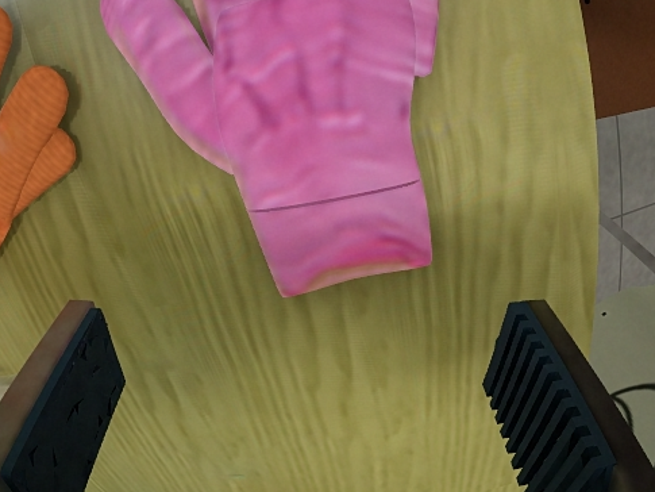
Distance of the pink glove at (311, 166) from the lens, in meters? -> 0.138 m.
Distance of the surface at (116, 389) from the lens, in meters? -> 0.085 m.
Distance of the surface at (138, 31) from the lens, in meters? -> 0.123 m.
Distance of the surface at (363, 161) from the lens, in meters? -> 0.138 m.
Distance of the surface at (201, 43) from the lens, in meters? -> 0.129 m.
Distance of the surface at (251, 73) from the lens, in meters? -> 0.126 m.
